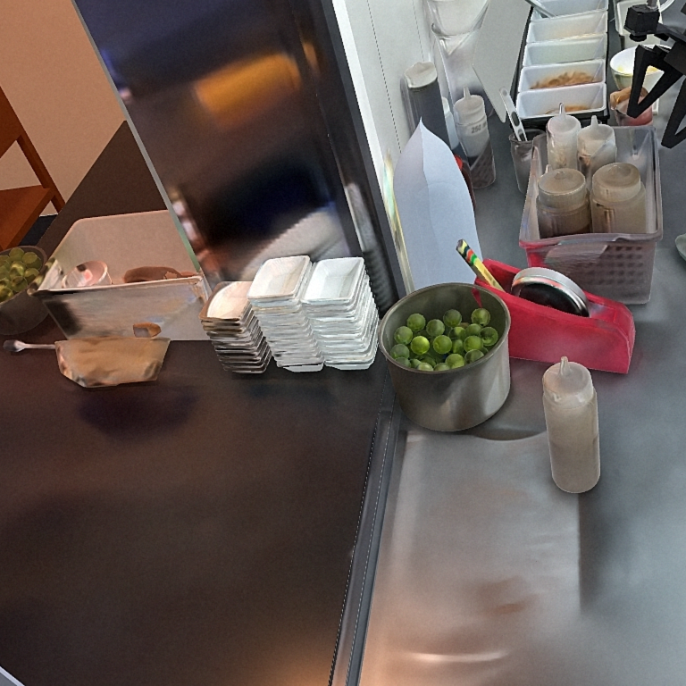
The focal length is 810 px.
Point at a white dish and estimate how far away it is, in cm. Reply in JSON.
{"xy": [342, 273], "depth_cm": 100.1}
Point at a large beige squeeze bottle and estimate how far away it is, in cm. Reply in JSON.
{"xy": [612, 196], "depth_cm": 95.7}
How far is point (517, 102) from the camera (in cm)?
132.3
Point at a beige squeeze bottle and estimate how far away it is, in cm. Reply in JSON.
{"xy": [577, 475], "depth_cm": 84.9}
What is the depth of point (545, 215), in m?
1.001
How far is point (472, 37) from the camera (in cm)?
138.3
